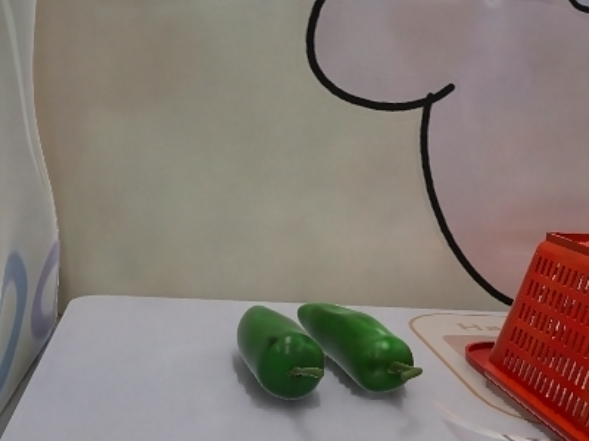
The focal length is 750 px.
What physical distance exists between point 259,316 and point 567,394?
0.193 m

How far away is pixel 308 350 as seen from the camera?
43.6 cm

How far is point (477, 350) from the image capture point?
56.4 centimetres

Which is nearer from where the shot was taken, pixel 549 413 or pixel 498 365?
pixel 549 413

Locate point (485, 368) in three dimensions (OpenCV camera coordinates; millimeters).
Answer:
(128, 100, 504)

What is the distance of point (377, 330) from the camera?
1.585 ft

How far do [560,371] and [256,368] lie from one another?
18.7 centimetres

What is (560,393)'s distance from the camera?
0.456 meters

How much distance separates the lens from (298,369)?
0.421 meters

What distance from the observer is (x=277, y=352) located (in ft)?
1.412

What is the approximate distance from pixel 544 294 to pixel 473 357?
0.231ft

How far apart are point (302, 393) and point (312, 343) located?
0.030 meters

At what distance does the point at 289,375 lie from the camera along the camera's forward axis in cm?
42.9

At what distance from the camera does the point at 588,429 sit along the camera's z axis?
42.4cm

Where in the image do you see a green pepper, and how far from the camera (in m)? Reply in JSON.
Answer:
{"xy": [279, 338], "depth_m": 0.436}

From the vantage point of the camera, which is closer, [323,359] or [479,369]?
[323,359]

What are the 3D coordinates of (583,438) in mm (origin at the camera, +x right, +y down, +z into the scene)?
(155, 117, 400)

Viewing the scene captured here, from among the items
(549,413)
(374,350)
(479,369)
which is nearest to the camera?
(549,413)
